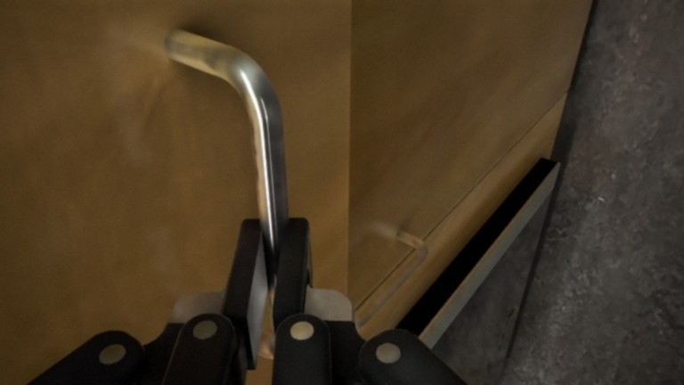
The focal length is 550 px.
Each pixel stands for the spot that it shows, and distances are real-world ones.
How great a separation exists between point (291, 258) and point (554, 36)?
22.03 inches

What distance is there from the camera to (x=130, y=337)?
117 mm

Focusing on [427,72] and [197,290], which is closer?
[197,290]

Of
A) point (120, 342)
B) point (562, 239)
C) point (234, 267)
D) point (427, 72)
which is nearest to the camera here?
point (120, 342)

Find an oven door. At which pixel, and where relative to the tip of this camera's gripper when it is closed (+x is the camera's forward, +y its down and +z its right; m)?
(503,250), offset (0.506, 0.055, 0.214)

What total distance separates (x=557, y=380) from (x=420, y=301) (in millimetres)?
779

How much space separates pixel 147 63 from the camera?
0.440 feet

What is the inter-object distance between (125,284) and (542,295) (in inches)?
41.60

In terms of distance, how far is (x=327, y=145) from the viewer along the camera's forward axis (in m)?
0.213

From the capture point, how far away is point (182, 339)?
11.6 centimetres

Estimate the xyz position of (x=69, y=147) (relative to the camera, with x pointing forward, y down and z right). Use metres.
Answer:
(0.125, -0.010, -0.062)

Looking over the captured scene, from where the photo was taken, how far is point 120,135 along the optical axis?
0.135 metres

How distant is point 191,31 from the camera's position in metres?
0.141

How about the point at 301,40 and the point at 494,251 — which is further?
the point at 494,251

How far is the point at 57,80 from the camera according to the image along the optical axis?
11.8 cm

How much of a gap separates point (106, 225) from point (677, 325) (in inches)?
41.17

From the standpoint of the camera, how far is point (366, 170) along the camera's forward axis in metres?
0.365

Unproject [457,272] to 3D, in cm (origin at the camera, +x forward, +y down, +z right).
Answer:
(59.1, 8.5, 12.3)
